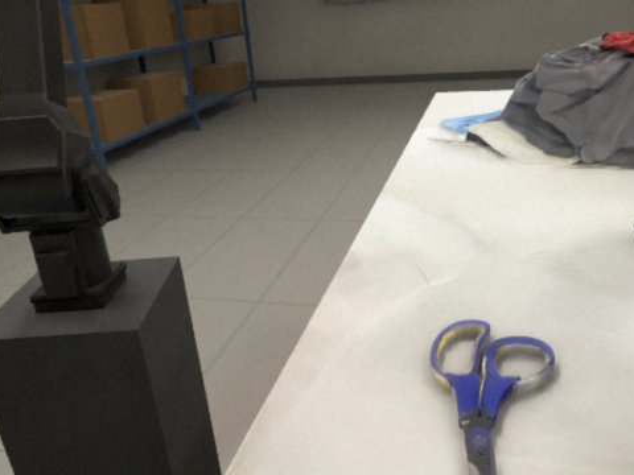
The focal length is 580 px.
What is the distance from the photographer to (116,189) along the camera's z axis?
0.514 metres

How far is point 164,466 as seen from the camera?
51.5 cm

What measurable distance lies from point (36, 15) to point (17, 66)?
0.137ft

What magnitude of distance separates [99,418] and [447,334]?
0.305m

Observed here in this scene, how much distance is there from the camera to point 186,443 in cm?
56.9

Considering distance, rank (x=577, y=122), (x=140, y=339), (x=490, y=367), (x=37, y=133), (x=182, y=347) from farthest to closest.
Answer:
1. (x=577, y=122)
2. (x=182, y=347)
3. (x=140, y=339)
4. (x=37, y=133)
5. (x=490, y=367)

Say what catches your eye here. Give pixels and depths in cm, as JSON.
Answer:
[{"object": "blue handled scissors", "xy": [481, 455], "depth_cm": 29.4}]

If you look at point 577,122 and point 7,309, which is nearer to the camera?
point 7,309

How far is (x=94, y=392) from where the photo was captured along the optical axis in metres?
0.484

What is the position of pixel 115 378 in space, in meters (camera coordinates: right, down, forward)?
(-0.166, 0.116, 0.478)

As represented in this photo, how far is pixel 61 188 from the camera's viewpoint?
437 millimetres

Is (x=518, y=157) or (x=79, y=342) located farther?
(x=518, y=157)

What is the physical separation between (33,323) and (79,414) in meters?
0.087

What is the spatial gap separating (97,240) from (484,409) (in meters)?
0.346

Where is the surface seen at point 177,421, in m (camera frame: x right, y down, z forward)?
(-0.131, 0.173, 0.545)

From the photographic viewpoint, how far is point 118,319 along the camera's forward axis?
18.80 inches

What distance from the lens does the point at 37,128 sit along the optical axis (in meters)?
0.430

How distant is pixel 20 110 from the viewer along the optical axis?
17.49 inches
